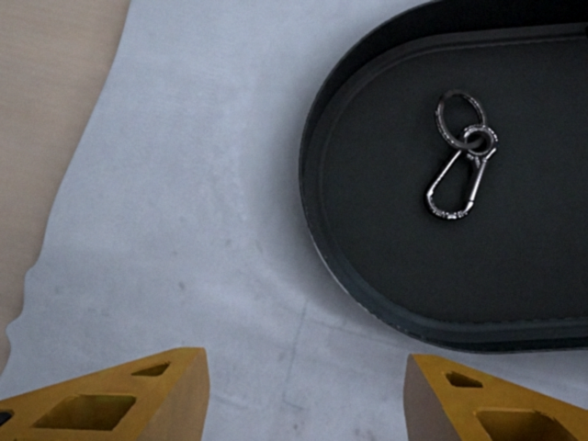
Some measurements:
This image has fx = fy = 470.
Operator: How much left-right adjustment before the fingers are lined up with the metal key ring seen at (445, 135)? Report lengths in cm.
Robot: Looks like 6.0 cm right.
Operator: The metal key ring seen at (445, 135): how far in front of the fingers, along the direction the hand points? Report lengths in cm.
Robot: 14.0 cm in the pointing direction.
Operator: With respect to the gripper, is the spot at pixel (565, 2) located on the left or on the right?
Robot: Pretty sure it's right.
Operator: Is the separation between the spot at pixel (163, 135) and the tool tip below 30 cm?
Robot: Yes.
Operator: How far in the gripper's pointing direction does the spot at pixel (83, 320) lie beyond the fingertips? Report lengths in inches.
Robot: It's 4.1 in.
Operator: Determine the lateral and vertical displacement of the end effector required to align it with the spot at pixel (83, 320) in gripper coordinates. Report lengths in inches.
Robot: The alignment correction needed for the spot at pixel (83, 320) in the gripper frame is 4.3 in left and 3.2 in down.
